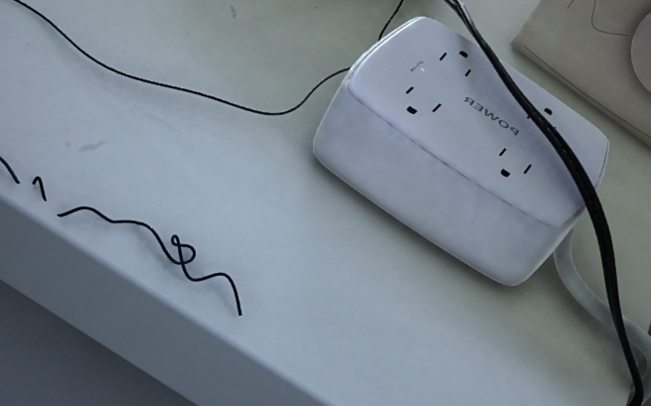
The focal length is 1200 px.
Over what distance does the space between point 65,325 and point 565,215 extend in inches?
7.67

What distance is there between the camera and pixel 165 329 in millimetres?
418

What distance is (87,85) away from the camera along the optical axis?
47.8 centimetres

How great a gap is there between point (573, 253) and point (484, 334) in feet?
0.270

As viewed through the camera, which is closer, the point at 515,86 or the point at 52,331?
the point at 52,331

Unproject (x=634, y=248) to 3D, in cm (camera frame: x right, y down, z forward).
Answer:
(14.1, 2.1, 54.4)

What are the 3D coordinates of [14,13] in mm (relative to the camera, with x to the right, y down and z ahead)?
(-126, -77, 493)

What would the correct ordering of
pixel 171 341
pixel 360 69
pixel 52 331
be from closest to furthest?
pixel 171 341 → pixel 52 331 → pixel 360 69

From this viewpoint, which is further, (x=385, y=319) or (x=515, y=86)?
(x=515, y=86)

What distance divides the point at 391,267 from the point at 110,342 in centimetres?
11.0

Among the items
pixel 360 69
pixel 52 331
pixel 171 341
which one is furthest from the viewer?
pixel 360 69

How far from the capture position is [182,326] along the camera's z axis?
0.414 metres

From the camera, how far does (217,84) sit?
1.677 feet

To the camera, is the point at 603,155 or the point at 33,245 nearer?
the point at 33,245

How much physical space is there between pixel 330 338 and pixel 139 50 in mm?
159

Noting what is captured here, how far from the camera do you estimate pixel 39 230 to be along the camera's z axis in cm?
41.8

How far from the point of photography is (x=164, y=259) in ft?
1.396

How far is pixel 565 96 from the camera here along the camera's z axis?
2.037 ft

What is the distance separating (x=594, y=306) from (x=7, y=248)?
0.751 ft

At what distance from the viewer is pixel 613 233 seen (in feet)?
1.792

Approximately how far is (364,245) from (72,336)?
0.378 ft

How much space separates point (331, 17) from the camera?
587 millimetres

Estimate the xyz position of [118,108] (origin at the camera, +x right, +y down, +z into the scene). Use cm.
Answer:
(-8.1, -3.7, 47.5)
